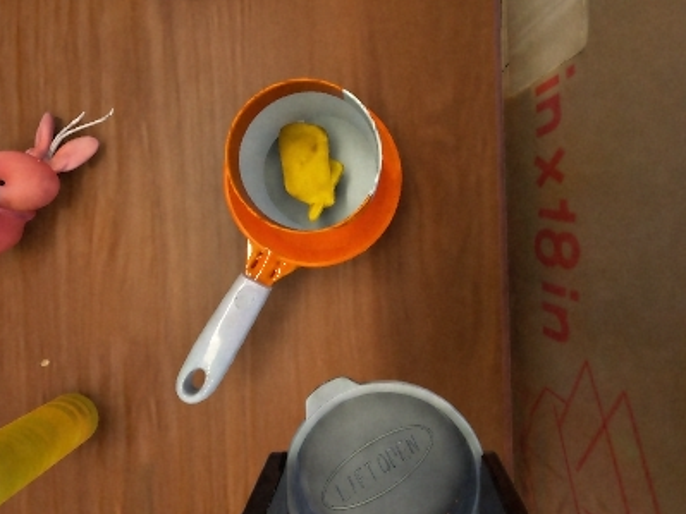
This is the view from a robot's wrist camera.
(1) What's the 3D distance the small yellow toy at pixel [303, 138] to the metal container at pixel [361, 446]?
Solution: around 140 mm
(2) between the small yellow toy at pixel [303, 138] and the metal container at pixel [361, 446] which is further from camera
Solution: the small yellow toy
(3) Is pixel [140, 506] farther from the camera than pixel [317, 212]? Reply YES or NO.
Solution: YES
